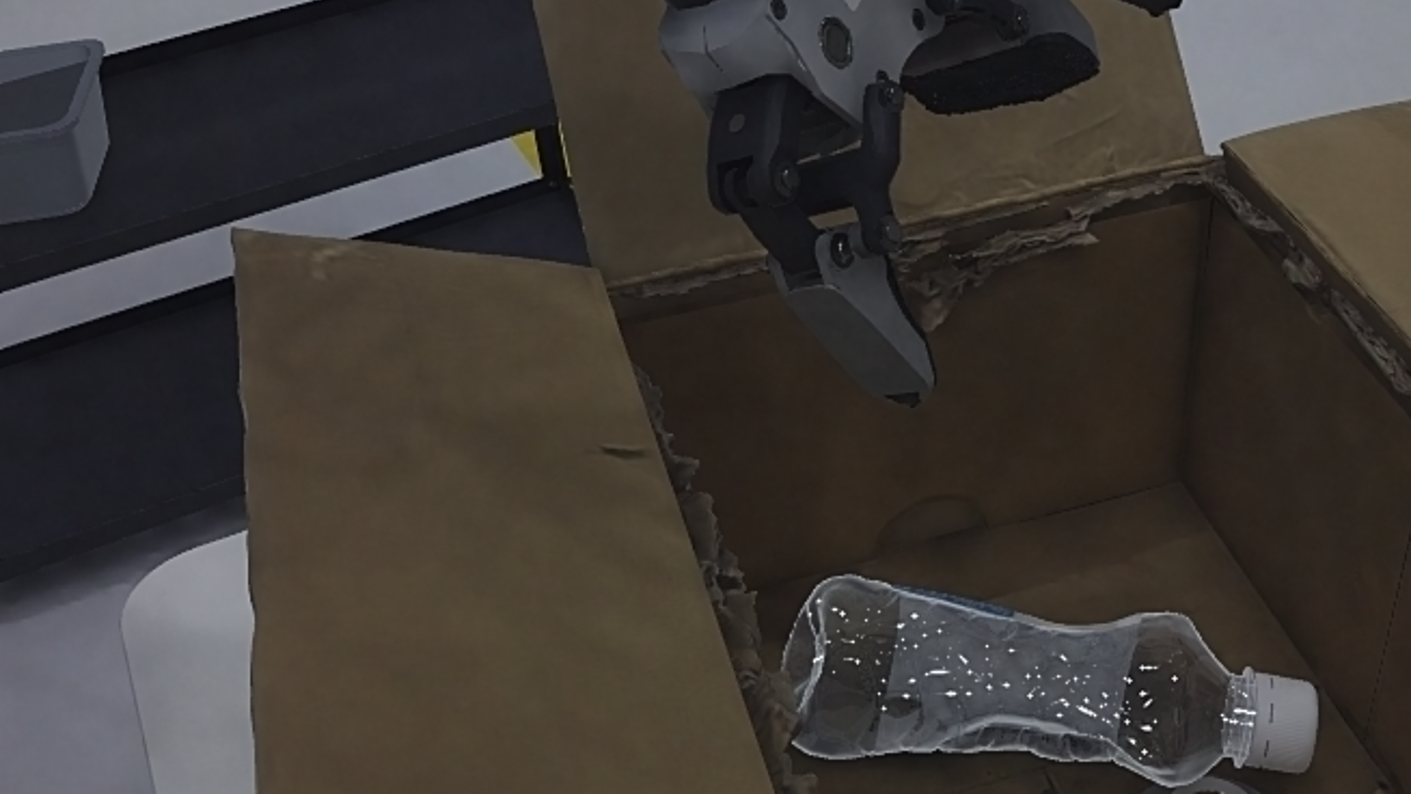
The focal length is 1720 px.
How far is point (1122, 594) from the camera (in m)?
0.660
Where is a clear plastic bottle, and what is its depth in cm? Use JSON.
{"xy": [926, 674], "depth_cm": 56.2}
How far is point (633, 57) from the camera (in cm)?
58.5
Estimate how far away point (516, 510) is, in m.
0.453
